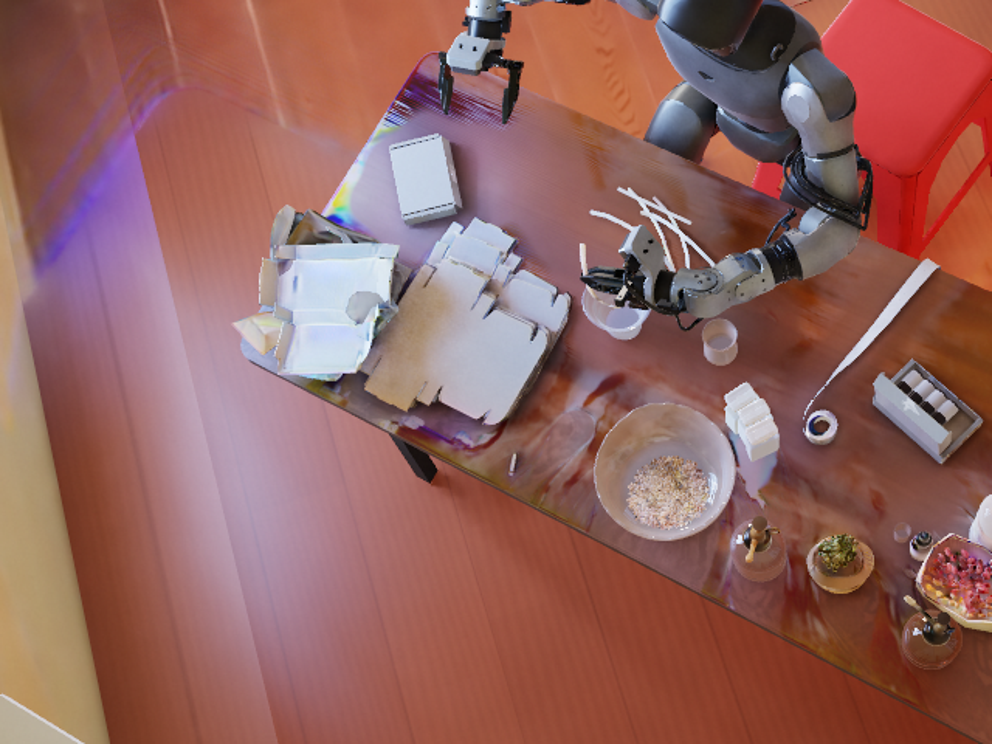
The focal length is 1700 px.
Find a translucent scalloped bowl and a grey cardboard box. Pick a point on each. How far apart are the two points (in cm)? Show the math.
Translucent scalloped bowl: at (617, 461), depth ≈ 241.7 cm
Grey cardboard box: at (919, 427), depth ≈ 227.8 cm
Offset across the image ≈ 39.8 cm
Depth offset = 241.7 - 227.8 = 13.9 cm
Distance = √(offset across the image² + depth offset²) = √(39.8² + 13.9²) = 42.2 cm
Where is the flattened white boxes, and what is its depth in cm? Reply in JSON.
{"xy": [521, 293], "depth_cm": 253.9}
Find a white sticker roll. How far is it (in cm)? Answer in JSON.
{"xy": [909, 285], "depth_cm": 245.3}
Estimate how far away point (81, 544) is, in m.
3.276
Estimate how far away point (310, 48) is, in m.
3.613
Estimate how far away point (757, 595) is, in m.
2.339
